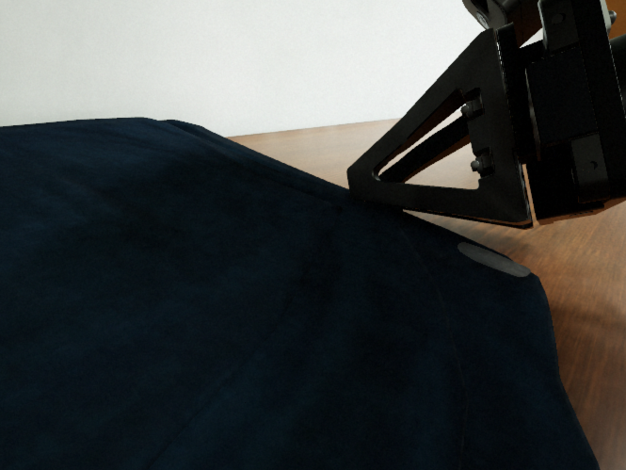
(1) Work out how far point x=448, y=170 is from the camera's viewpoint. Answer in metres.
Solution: 0.307 meters.
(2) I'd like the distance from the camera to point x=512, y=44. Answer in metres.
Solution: 0.124 meters.
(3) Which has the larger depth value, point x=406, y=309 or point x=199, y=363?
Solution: Point x=406, y=309.
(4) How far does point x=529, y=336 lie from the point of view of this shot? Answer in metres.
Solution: 0.104 meters.
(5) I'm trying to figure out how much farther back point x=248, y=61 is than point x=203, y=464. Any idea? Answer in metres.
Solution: 0.259 meters.
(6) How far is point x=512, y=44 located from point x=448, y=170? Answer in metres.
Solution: 0.189 meters.
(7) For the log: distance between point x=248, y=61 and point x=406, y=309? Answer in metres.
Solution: 0.284 meters.
